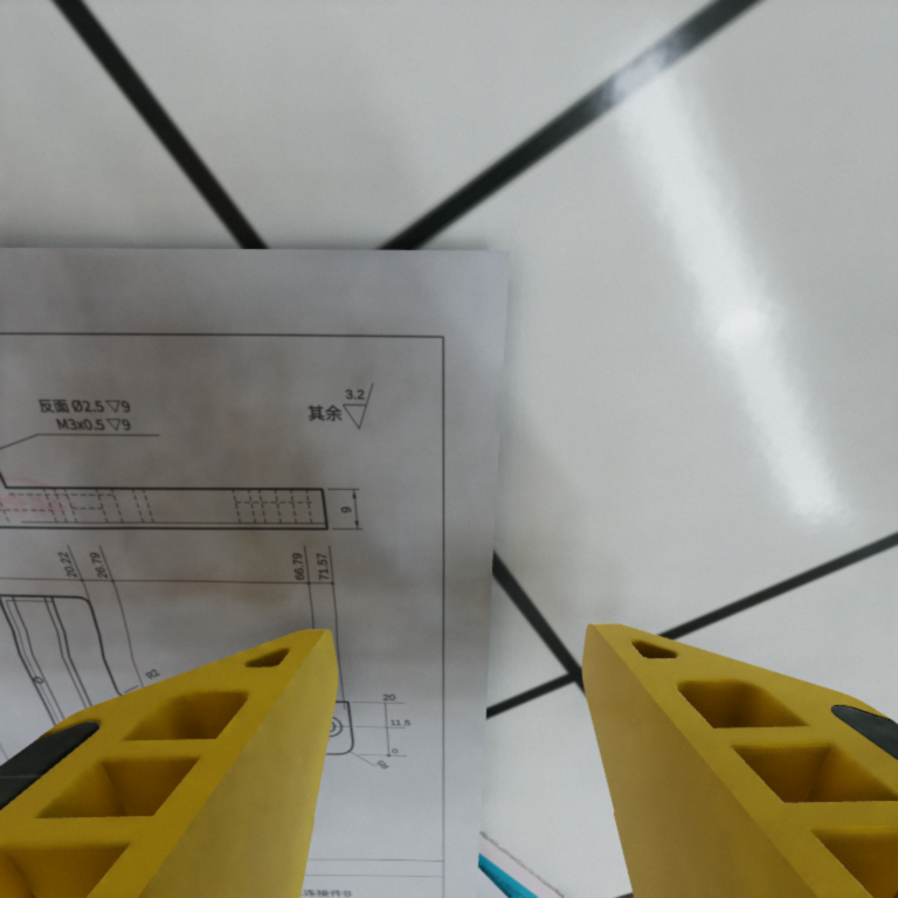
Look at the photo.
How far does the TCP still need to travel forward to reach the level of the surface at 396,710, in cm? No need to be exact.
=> About 1 cm.
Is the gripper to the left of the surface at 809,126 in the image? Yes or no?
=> Yes.
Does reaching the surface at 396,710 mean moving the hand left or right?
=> Left.
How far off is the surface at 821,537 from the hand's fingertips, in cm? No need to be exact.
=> About 8 cm.
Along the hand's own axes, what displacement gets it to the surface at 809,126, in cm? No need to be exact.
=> Right by 5 cm, then up by 8 cm, then forward by 2 cm.
